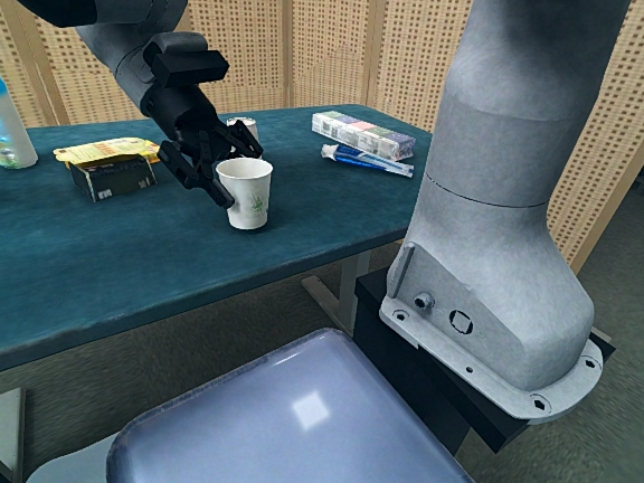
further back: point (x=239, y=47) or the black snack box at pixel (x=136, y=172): point (x=239, y=47)
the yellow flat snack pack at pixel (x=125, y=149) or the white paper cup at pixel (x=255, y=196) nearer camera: the white paper cup
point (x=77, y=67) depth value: 46.3 in
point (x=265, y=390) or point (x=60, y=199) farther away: point (x=60, y=199)
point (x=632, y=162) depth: 38.9 in
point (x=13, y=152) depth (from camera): 24.2 in
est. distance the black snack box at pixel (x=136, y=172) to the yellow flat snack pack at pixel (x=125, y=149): 1.6 in
